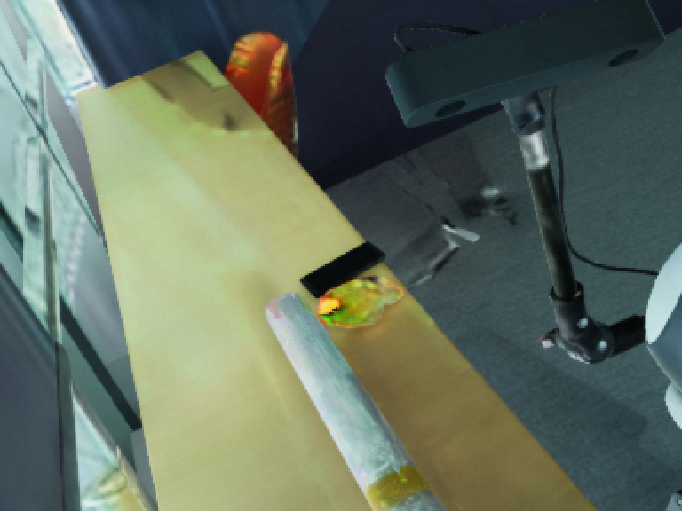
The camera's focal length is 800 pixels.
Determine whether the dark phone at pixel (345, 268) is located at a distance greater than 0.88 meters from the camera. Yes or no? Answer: Yes
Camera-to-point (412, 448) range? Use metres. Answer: Around 1.02 meters
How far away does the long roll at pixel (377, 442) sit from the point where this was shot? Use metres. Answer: Around 0.95 meters
